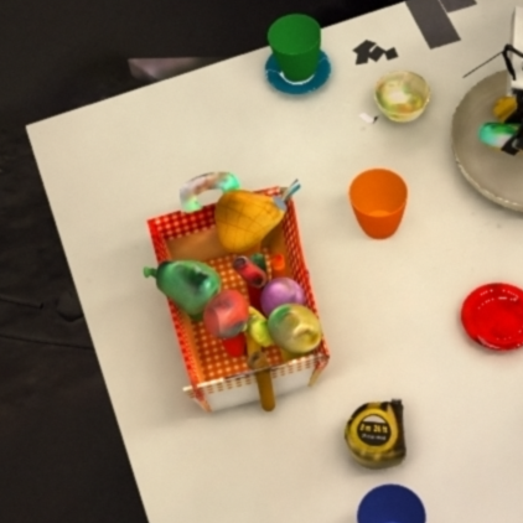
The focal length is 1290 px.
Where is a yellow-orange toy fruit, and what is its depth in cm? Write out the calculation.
Location: (248, 207)
Opposite edges: (228, 191), (276, 225)
Apparent span = √((276 - 228)² + (225 - 191)²) = 59 px
True span ≈ 7.4 cm
Distance from the camera = focal length × true span / apparent span = 1290 × 7.4 / 59 = 161.8 cm
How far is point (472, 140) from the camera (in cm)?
182.9
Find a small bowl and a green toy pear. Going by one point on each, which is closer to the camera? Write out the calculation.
Small bowl: pixel (392, 99), depth ≈ 188.2 cm
Green toy pear: pixel (180, 288), depth ≈ 158.5 cm
Comparison: 158.5 < 188.2
Closer: green toy pear
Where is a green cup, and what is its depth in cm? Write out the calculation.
Location: (290, 37)
Opposite edges: (294, 14), (294, 81)
Apparent span = 81 - 14 = 67 px
True span ≈ 9.7 cm
Distance from the camera = focal length × true span / apparent span = 1290 × 9.7 / 67 = 186.8 cm
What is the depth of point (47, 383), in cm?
252.9
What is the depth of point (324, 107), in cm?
188.9
